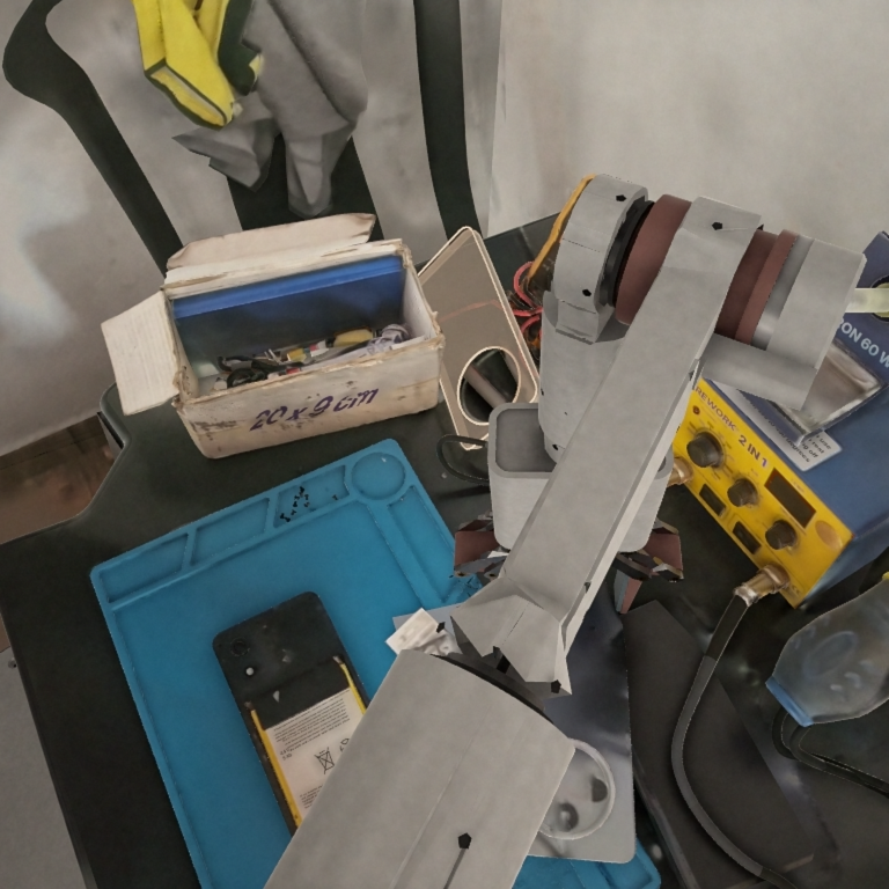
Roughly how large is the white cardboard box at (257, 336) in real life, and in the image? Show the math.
Actual size ≈ 23.2 cm
Edge pixels: (113, 370), (427, 298)
Size in pixels = √((427 − 113)² + (370 − 298)²) = 322 px
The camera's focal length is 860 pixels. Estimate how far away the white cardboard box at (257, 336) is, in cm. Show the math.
Distance = focal length × actual size / size in pixels = 860 × 23.2 / 322 = 62.0 cm
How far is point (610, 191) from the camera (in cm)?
28.6
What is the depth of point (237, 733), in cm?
54.3
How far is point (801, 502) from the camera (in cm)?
53.0
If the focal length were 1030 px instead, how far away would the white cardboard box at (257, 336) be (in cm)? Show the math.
Distance = focal length × actual size / size in pixels = 1030 × 23.2 / 322 = 74.2 cm
